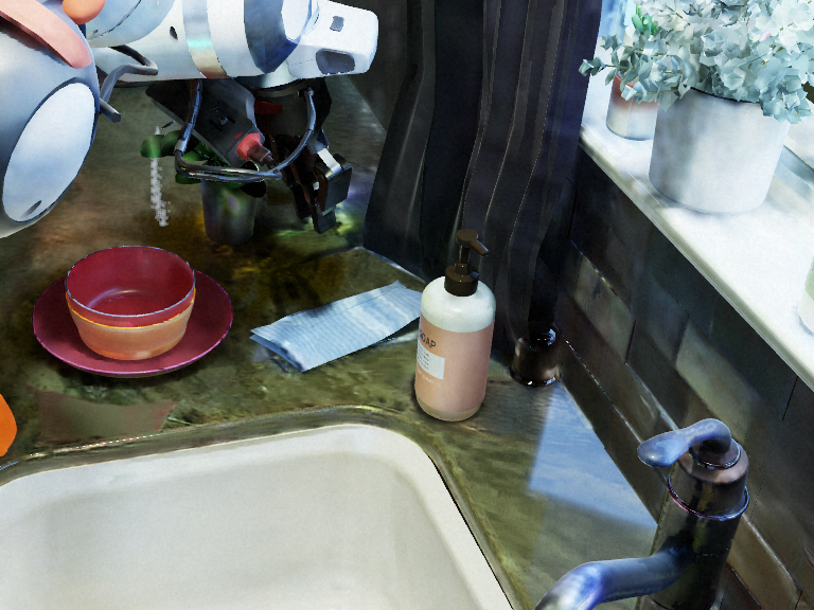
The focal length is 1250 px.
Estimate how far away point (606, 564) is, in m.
0.66
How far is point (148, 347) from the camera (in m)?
1.15
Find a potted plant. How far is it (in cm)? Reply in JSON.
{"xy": [700, 147], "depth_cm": 90.4}
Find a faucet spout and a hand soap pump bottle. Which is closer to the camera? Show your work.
Faucet spout: pixel (639, 572), depth ≈ 70.2 cm
Hand soap pump bottle: pixel (448, 317), depth ≈ 107.0 cm
Depths: 70.2 < 107.0
Answer: faucet spout
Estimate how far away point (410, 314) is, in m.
1.24
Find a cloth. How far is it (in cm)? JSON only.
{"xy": [379, 319], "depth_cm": 123.7}
